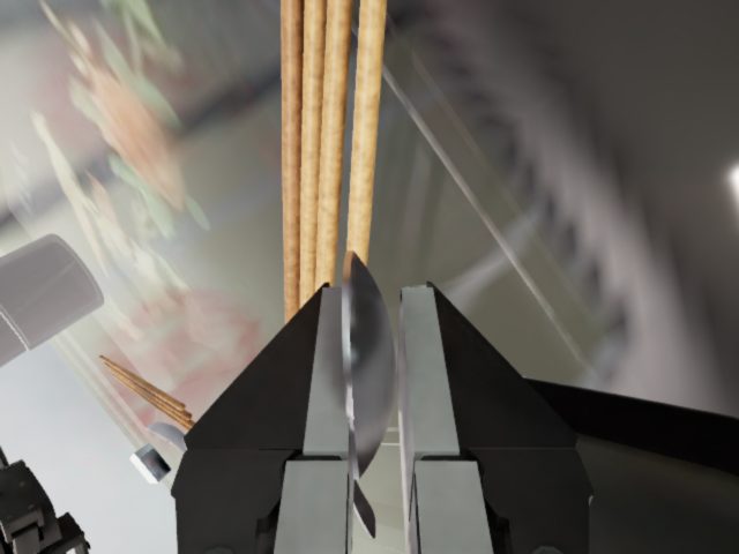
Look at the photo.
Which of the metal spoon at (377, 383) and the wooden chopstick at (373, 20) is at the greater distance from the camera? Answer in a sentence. Given the metal spoon at (377, 383) and the wooden chopstick at (373, 20), the farther one from the lens is the wooden chopstick.
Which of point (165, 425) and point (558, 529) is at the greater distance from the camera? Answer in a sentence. Given point (165, 425) and point (558, 529), the farther one from the lens is point (165, 425).
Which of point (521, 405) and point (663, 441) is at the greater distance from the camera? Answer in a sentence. Given point (521, 405) and point (663, 441), the farther one from the lens is point (663, 441).
